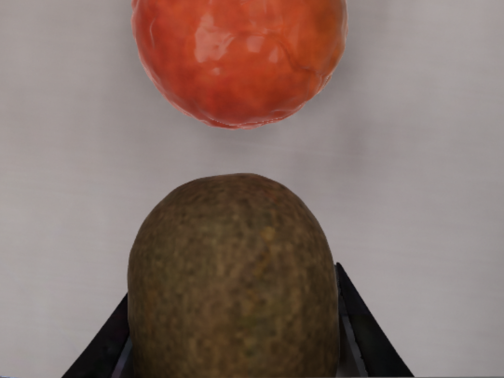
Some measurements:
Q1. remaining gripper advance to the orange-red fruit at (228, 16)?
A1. approx. 0.048m

